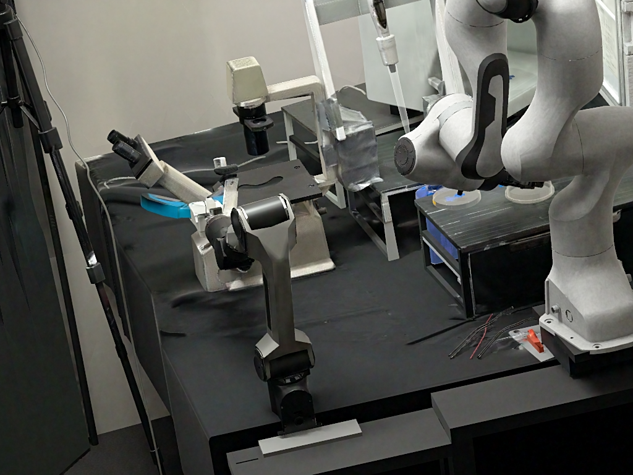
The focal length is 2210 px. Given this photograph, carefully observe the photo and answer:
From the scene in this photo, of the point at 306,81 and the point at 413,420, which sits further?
the point at 306,81

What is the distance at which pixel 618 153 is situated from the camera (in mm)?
3802

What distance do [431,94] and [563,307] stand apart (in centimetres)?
81.9

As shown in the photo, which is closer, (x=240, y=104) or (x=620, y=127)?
(x=620, y=127)

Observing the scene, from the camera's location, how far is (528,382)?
395.6 cm

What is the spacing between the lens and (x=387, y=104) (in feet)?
15.696

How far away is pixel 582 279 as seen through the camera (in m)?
3.878

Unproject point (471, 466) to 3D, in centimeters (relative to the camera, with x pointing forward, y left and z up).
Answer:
(389.9, -27.4, -40.3)

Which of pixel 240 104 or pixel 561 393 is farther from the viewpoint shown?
pixel 240 104

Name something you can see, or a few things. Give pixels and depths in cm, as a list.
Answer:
- pipette [385, 36]: 434.8 cm

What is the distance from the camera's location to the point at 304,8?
14.182 ft

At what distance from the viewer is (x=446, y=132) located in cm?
396.5

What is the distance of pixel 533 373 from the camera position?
156.74 inches

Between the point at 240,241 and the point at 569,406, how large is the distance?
2.118 ft

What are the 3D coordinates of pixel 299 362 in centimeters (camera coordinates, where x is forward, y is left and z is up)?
(391.6, 3.0, -22.2)

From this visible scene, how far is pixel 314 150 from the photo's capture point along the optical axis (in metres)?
4.772

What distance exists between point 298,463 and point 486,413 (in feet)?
1.118

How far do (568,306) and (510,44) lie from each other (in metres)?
1.047
